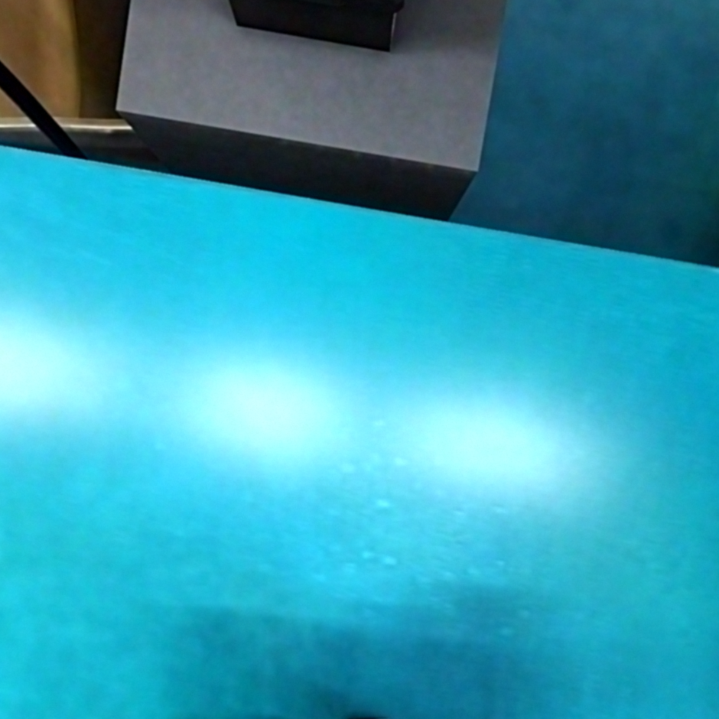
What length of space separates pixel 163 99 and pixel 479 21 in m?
0.124

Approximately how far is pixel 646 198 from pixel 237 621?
1.020 meters

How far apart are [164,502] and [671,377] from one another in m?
0.204

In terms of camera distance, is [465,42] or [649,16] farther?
[649,16]

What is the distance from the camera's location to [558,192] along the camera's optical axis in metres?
0.931

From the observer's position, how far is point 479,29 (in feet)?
0.654

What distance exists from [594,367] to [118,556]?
0.200 m

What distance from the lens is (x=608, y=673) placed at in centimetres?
18.7

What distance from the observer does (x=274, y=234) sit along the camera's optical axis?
19.2 centimetres

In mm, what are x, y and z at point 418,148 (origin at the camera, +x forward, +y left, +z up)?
(197, -22, 79)

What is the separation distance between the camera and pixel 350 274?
0.192 meters

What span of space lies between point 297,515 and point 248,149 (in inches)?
5.92

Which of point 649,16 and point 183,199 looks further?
point 649,16

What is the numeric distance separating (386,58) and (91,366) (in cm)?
16.3

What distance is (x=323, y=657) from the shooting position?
0.185 m

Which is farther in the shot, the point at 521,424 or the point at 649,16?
the point at 649,16

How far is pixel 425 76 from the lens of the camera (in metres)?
0.198

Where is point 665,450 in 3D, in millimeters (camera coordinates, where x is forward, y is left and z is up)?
(191, -120, -37)

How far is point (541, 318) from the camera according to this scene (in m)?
0.193

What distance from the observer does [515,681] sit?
0.186m

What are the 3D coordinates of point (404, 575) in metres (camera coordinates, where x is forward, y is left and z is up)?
(0.187, -0.018, -0.086)
